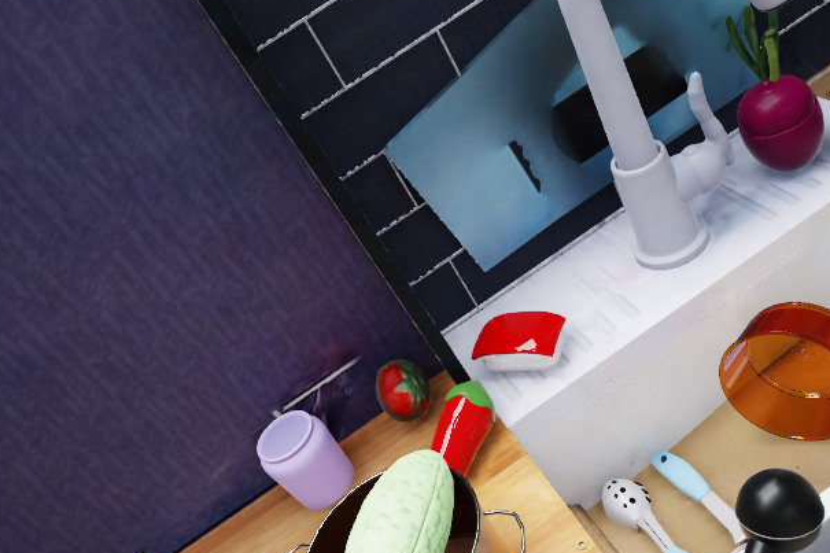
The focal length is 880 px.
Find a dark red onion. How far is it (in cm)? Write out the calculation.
Position in the image: (788, 131)
Opposite edges: (768, 15), (786, 171)
Size in the image = √((786 - 768)² + (171 - 15)²) = 157 px
Real size ≈ 10.4 cm
Distance = focal length · real size / size in the image = 880 · 10.4 / 157 = 58.3 cm
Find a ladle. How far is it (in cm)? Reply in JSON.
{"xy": [683, 476], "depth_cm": 56.8}
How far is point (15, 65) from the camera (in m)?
0.43
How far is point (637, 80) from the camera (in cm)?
60.6
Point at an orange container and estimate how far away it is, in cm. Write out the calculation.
Position in the image: (801, 356)
Opposite edges: (788, 438), (798, 301)
Size in the image = √((798 - 788)² + (438 - 301)²) = 137 px
Real size ≈ 8.9 cm
Distance = focal length · real size / size in the image = 880 · 8.9 / 137 = 57.2 cm
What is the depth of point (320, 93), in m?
0.54
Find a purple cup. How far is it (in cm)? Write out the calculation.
Position in the image: (317, 461)
Opposite edges: (270, 423), (342, 495)
Size in the image = √((342 - 270)² + (495 - 423)²) = 102 px
Real size ≈ 6.6 cm
Distance = focal length · real size / size in the image = 880 · 6.6 / 102 = 56.9 cm
